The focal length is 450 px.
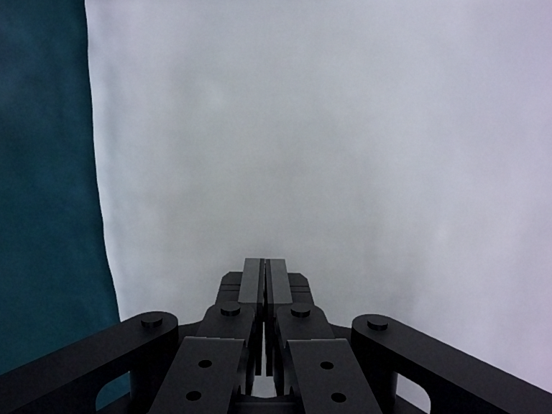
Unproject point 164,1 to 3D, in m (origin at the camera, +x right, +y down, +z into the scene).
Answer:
(-0.039, -0.072, 0.159)

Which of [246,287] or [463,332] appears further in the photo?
[463,332]

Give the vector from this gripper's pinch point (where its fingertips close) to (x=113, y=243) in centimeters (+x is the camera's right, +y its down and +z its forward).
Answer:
(-6.1, -1.4, 3.0)

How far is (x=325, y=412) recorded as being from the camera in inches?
2.77

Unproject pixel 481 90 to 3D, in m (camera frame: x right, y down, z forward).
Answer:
(0.079, -0.045, 0.175)

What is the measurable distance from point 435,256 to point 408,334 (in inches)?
3.84

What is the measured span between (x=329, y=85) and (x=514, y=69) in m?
0.071

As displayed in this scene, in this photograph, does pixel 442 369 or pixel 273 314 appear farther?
pixel 273 314

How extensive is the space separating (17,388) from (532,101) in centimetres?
19.0

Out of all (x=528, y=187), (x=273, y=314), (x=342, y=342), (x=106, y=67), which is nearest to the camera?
(x=342, y=342)

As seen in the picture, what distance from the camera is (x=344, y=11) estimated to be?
0.165 m

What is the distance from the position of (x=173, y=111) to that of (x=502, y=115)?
128 millimetres

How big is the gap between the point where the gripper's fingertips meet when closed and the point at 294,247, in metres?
0.042

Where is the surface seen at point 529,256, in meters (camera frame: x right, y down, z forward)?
(0.108, 0.021, 0.193)

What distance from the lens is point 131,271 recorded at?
0.184 m

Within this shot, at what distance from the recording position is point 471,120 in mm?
178

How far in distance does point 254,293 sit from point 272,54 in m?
0.091

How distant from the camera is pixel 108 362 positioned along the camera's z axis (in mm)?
90

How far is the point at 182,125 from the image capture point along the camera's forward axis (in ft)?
0.563

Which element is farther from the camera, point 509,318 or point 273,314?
point 509,318

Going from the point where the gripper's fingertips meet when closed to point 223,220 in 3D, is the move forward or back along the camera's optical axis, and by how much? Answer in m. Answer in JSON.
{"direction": "forward", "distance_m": 0.032}

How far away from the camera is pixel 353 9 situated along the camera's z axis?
16.5cm

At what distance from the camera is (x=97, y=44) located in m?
0.163

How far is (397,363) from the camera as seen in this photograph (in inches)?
3.81

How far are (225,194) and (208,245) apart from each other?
2.3 cm

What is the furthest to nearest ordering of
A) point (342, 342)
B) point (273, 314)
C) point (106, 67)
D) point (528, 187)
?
point (528, 187) → point (106, 67) → point (273, 314) → point (342, 342)

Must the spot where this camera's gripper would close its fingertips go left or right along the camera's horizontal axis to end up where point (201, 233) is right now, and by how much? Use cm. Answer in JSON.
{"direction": "left", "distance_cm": 2.6}
